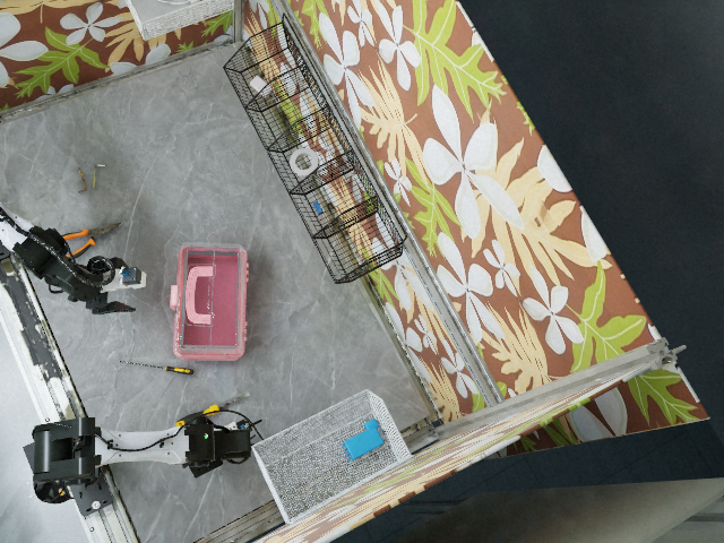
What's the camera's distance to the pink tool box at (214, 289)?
about 1.66 m
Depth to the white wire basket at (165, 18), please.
about 1.62 m
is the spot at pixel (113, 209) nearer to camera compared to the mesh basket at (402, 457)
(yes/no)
no
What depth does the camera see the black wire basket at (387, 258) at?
about 1.53 m
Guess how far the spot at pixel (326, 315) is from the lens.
about 1.81 m
